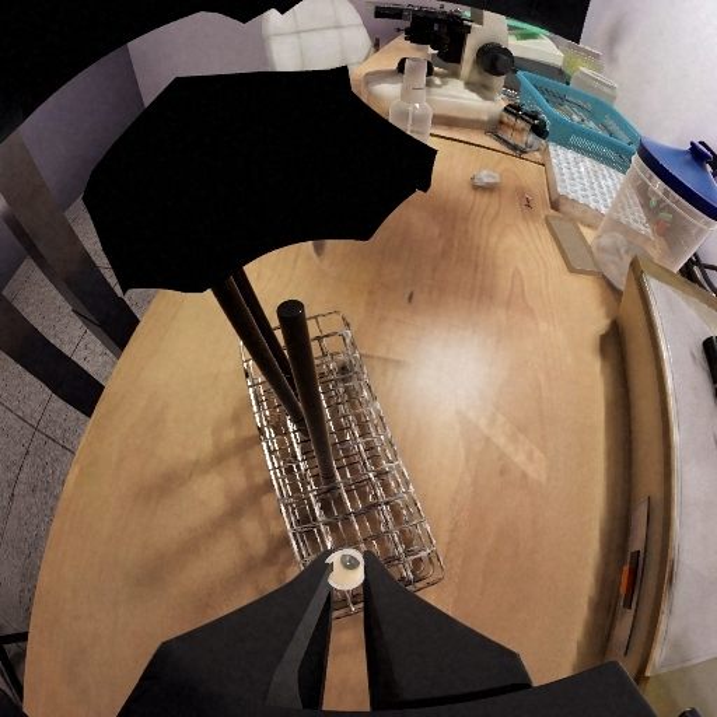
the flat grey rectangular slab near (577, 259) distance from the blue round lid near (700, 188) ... 15.2 cm
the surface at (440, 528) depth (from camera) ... 19.8 cm
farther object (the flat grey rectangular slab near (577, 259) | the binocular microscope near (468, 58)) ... The binocular microscope
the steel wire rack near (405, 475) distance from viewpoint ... 16.2 cm
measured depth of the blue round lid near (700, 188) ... 17.1 cm
